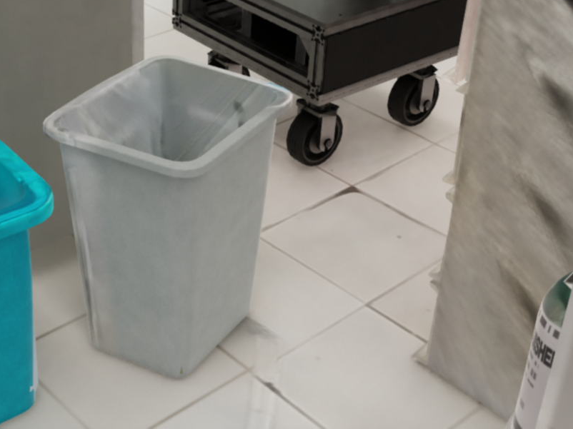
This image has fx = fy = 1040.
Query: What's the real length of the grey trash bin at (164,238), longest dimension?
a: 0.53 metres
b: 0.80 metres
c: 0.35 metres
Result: a
